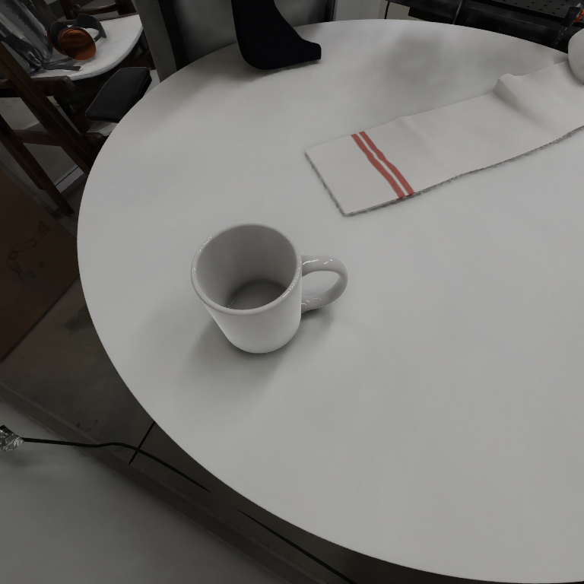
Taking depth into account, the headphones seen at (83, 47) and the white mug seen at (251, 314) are 1.221 meters apart.
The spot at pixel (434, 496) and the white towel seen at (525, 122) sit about 0.526 meters from each other.
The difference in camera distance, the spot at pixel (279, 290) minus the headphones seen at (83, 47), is -0.584 meters.
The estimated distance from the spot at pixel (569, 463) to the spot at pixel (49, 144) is 1.483 meters.
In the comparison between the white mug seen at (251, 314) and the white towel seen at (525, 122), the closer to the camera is the white mug.
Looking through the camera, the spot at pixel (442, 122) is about 0.429 meters away.
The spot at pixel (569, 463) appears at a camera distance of 0.224 meters.
